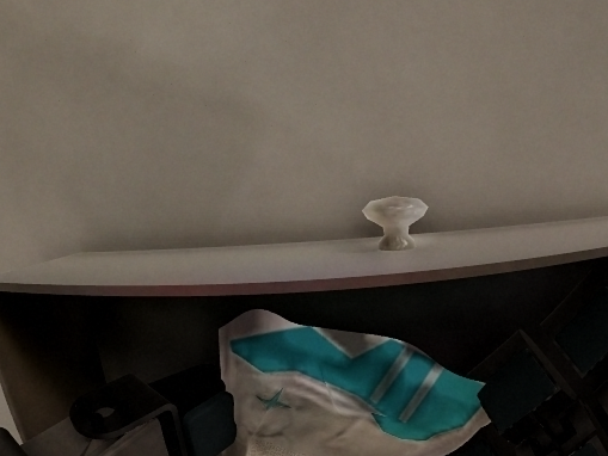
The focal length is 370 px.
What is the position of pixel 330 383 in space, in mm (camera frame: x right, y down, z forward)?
(8, 47, 105)

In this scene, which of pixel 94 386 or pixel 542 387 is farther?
pixel 94 386

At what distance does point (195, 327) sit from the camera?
0.417 feet

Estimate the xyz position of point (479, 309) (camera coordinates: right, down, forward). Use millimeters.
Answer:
(64, 31, 124)

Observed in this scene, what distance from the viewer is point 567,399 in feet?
0.28

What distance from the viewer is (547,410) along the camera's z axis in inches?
3.45

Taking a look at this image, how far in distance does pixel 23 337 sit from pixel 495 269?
129 millimetres

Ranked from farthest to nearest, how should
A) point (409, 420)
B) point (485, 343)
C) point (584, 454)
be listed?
point (485, 343), point (409, 420), point (584, 454)

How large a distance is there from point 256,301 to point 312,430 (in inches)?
1.87

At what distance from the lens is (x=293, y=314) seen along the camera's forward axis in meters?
0.13

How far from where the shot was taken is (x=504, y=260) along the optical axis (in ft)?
0.23

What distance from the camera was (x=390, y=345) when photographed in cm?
10.5

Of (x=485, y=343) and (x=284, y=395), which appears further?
(x=485, y=343)

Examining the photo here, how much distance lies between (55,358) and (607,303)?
6.83 inches

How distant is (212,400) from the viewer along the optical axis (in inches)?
3.81

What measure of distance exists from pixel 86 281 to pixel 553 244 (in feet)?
0.38

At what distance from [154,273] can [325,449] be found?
73mm

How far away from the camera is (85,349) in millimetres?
121

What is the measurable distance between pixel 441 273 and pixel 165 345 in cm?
10.5

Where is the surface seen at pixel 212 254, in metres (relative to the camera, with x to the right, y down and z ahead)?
(-0.028, 0.008, 0.109)

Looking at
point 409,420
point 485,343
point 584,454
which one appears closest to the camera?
point 584,454

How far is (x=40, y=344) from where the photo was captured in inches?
3.76

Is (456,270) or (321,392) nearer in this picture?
(456,270)
